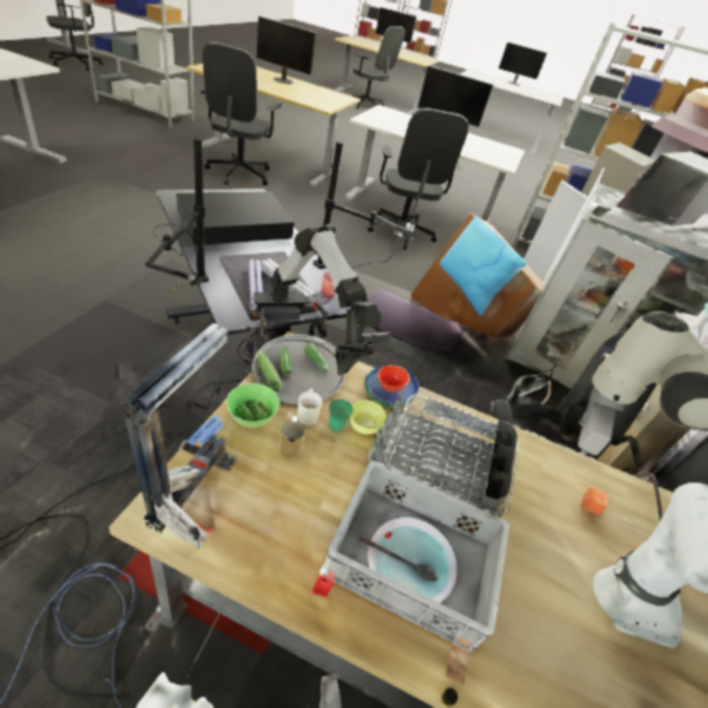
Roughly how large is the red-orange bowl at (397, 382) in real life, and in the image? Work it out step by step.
Physical span ≈ 10.5 cm
Edges: (378, 378), (408, 378)
Apparent span = 408 - 378 = 30 px
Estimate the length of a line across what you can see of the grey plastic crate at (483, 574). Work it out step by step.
Physical span ≈ 39.7 cm
Edges: (342, 517), (500, 591)
Apparent span = √((500 - 342)² + (591 - 517)²) = 174 px
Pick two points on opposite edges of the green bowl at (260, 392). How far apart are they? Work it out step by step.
Physical span ≈ 15.7 cm
Edges: (226, 405), (278, 405)
Apparent span = 278 - 226 = 52 px
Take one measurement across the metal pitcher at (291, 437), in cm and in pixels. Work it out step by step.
Physical span ≈ 12.1 cm
Edges: (288, 457), (295, 416)
Apparent span = √((295 - 288)² + (457 - 416)²) = 42 px
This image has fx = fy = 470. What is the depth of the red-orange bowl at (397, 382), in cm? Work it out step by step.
Distance from the camera = focal length · physical span / apparent span = 470 · 10.5 / 30 = 164.5 cm
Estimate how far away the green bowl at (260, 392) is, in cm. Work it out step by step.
Distance from the camera = focal length · physical span / apparent span = 470 · 15.7 / 52 = 141.9 cm
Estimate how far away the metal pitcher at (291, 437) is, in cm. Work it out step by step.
Distance from the camera = focal length · physical span / apparent span = 470 · 12.1 / 42 = 135.4 cm
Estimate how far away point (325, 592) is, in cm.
112.8
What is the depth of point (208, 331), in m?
1.072
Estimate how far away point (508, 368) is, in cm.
313.7
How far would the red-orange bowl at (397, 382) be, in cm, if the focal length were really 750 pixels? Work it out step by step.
Distance from the camera = focal length · physical span / apparent span = 750 · 10.5 / 30 = 262.5 cm
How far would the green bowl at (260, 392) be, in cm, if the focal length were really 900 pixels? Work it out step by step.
Distance from the camera = focal length · physical span / apparent span = 900 · 15.7 / 52 = 271.7 cm
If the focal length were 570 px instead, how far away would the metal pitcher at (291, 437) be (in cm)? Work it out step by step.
Distance from the camera = focal length · physical span / apparent span = 570 · 12.1 / 42 = 164.2 cm
